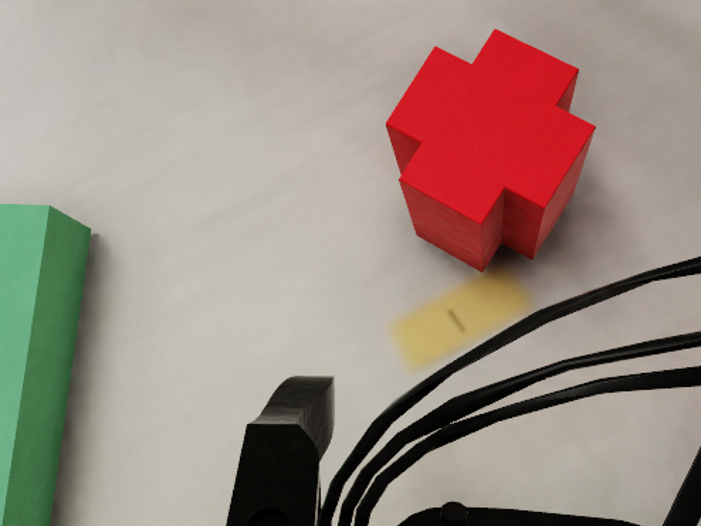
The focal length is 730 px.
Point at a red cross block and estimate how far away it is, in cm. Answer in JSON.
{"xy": [473, 177], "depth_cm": 15.3}
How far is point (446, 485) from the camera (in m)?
0.186
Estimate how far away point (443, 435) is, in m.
0.068
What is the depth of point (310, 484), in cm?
9.6
